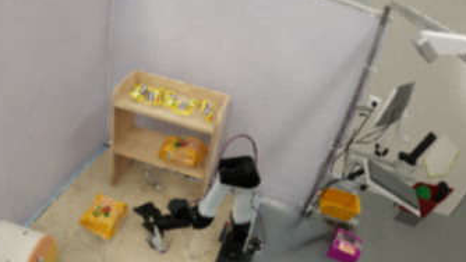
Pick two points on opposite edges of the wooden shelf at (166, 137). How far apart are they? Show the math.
Real size: about 41.0 cm
Edges: (110, 124), (216, 150)
Size in pixels = sqrt((216 - 110)^2 + (150 - 124)^2) = 109 px
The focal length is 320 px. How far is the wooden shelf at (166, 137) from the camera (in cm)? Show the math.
Depth = focal length * real size / size in pixels = 320 * 41.0 / 109 = 120.4 cm
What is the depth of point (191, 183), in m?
1.450
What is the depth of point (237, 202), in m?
1.050
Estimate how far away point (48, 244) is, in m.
0.820
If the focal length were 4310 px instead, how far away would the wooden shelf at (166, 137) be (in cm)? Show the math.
Depth = focal length * real size / size in pixels = 4310 * 41.0 / 109 = 1621.2 cm
